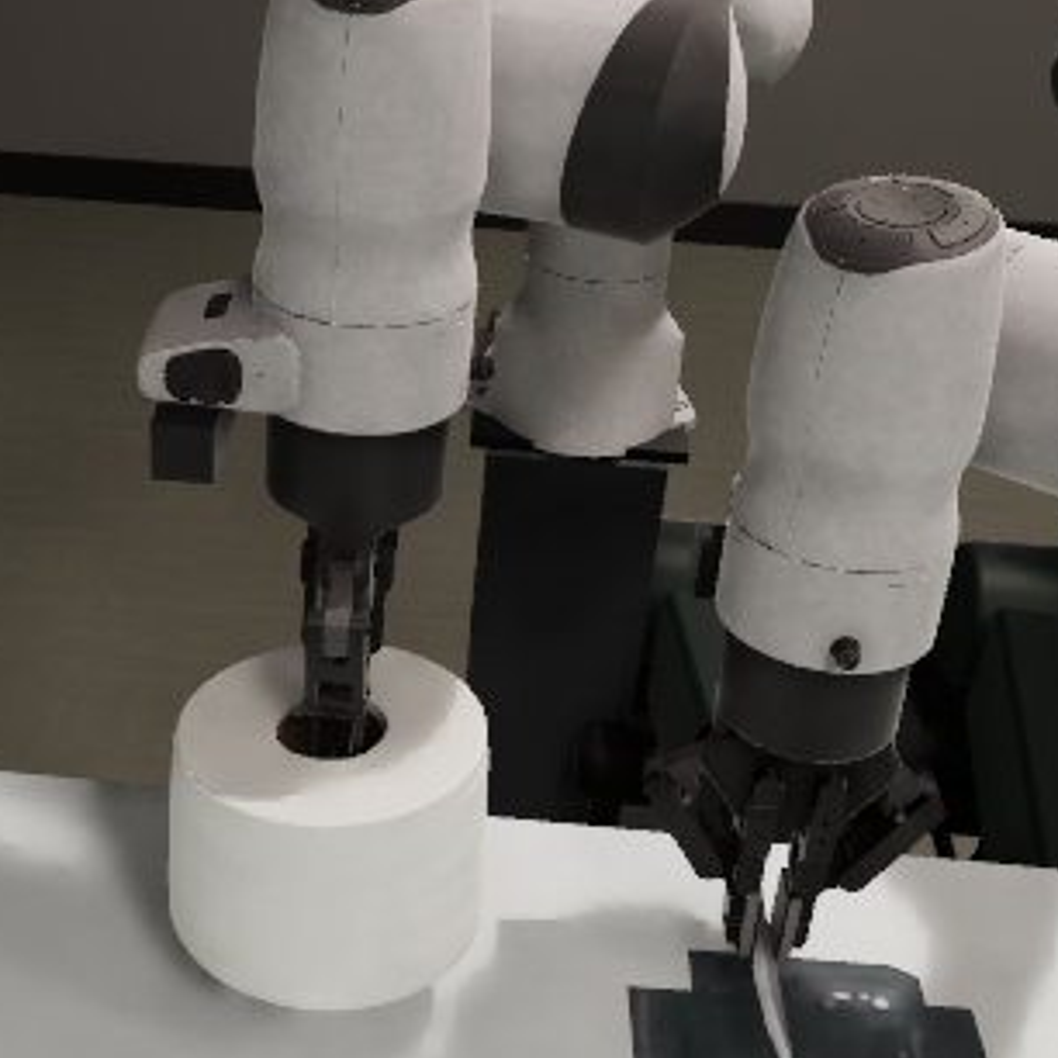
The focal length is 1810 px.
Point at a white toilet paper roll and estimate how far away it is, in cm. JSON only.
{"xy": [347, 848], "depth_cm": 72.3}
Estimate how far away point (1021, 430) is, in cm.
70.3
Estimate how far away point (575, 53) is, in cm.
69.5
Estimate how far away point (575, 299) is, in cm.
136.3
